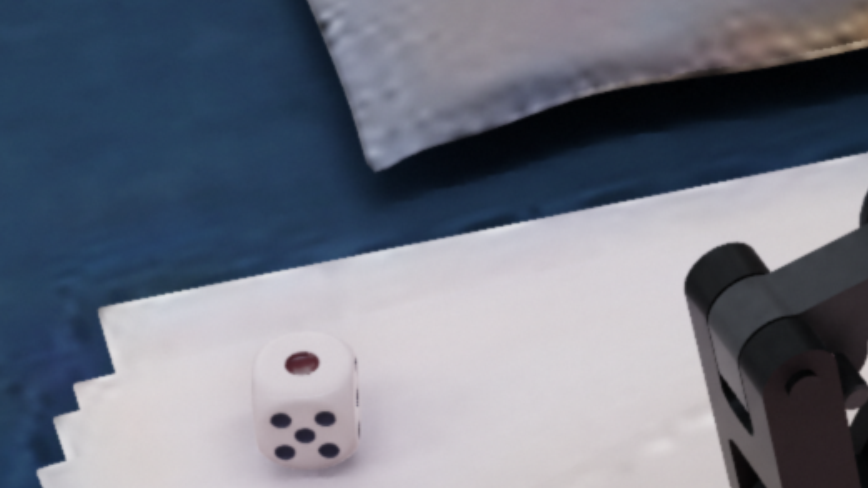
The camera sees the white die at a depth of 70 cm.
The estimated width of the white die is 2 cm.
